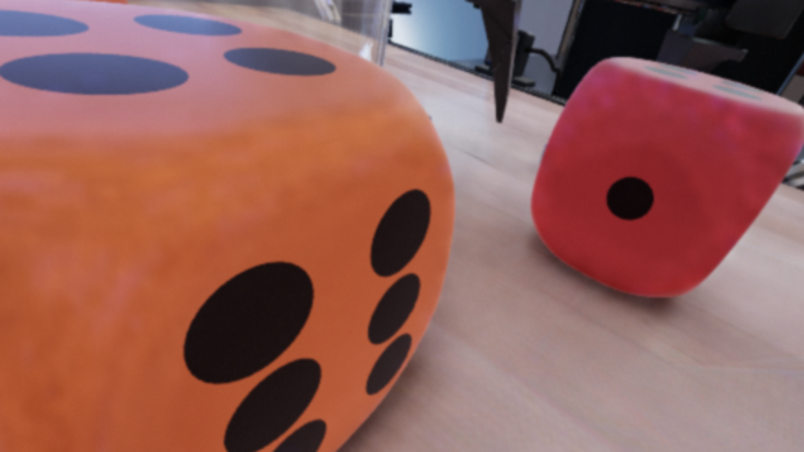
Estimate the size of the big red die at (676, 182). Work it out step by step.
Actual size ≈ 7.7 cm
Opposite edges: (556, 122), (754, 221)
Size in the image = √((754 - 556)² + (221 - 122)²) = 221 px
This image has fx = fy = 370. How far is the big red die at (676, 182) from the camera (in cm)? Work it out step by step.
Depth = focal length × actual size / size in the image = 370 × 7.7 / 221 = 12.9 cm
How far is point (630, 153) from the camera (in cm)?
13.4
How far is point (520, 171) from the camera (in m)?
0.255
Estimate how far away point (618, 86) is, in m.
0.130
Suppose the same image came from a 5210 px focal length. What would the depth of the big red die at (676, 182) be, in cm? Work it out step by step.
Depth = focal length × actual size / size in the image = 5210 × 7.7 / 221 = 181.5 cm
